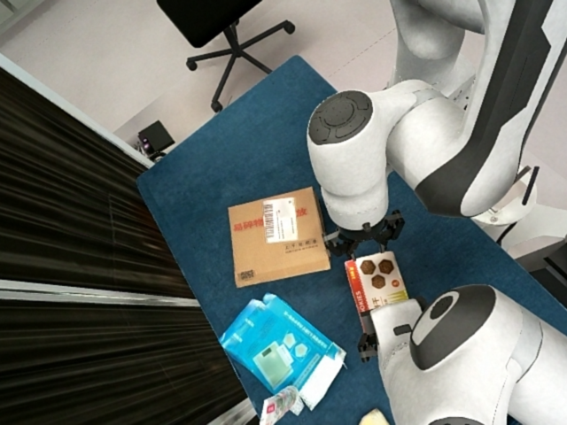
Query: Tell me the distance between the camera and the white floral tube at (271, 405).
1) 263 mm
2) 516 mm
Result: 2
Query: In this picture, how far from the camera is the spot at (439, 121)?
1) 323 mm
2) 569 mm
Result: 1
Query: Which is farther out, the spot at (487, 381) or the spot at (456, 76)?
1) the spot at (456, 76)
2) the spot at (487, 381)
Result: 1
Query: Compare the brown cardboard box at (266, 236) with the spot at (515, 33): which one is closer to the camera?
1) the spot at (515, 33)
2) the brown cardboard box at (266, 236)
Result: 1
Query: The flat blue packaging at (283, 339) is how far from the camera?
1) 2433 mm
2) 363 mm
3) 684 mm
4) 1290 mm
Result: 3
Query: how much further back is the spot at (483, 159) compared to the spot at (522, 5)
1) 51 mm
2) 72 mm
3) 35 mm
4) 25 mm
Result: 2
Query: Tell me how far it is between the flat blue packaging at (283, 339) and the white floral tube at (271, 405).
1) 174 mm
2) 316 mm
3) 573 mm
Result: 1
